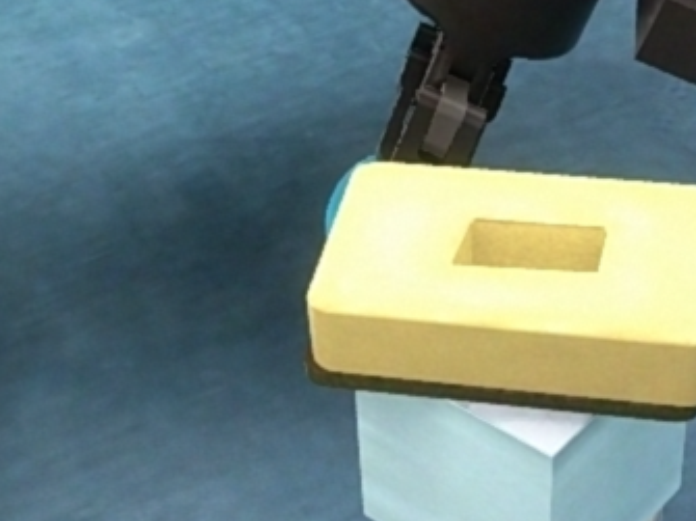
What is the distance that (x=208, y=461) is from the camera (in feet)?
2.099

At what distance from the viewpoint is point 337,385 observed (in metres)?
0.469

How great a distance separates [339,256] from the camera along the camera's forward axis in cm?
47.1

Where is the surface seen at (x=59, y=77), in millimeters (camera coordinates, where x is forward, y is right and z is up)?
(855, -145, 92)

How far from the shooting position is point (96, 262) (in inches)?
29.02

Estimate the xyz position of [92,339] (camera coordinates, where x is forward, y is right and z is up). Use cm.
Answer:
(69.8, -10.4, -3.2)

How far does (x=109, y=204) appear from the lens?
30.29 inches

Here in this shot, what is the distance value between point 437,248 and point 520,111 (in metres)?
0.350

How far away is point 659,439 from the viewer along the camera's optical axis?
49.9cm

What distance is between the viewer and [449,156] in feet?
1.964

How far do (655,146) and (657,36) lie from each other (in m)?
0.196

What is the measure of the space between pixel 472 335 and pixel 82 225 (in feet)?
1.138

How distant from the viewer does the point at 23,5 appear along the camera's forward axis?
91.4cm
